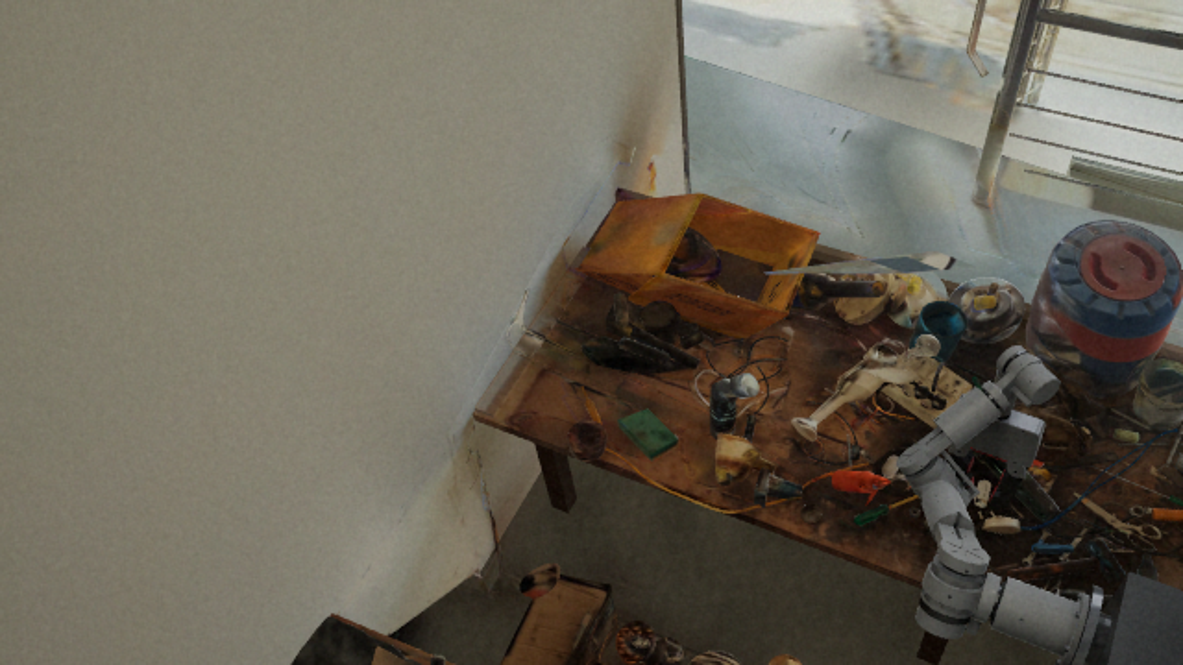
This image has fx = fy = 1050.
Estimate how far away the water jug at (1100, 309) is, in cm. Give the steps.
Real size ≈ 38.9 cm
Edges: (1066, 378), (1142, 227)
Apparent size = sqrt((1142 - 1066)^2 + (378 - 227)^2) = 169 px
Distance from the camera = focal length * real size / apparent size = 1050 * 38.9 / 169 = 241.7 cm
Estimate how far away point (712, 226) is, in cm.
290.2
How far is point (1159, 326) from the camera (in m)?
2.350
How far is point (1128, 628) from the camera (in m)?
1.656
